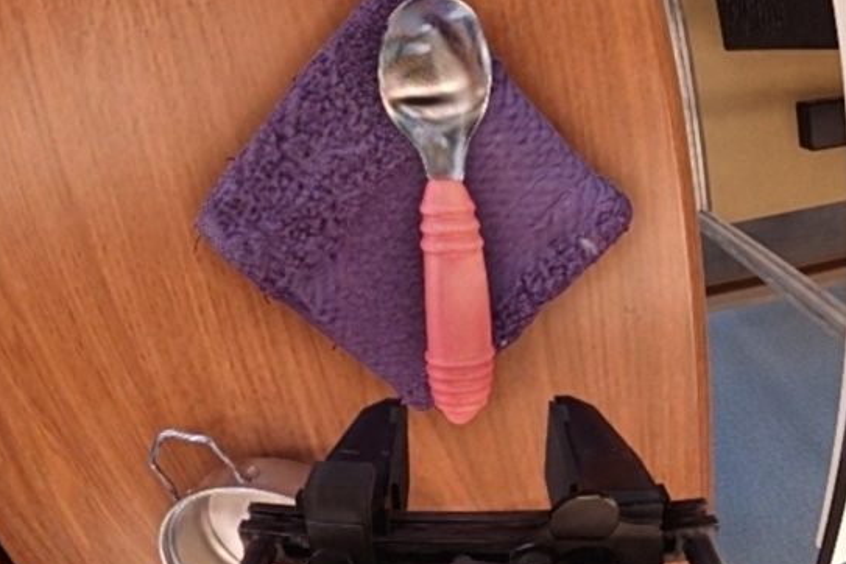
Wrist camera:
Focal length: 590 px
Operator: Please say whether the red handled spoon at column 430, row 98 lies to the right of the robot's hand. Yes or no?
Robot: no
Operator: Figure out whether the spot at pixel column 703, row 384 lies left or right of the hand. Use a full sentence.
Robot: The lateral correction needed for the spot at pixel column 703, row 384 is to the right.
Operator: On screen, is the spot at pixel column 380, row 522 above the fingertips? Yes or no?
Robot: No.
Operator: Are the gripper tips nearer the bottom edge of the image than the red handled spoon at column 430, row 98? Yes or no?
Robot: Yes.
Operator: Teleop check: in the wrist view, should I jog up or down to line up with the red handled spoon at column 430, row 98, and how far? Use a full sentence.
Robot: Relative to where the jaws point in the wrist view, the red handled spoon at column 430, row 98 is 8.6 centimeters up.
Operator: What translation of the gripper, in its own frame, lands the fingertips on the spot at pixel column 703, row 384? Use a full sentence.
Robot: The gripper should go 8.8 centimeters right, 1.5 centimeters down and 5.4 centimeters forward.
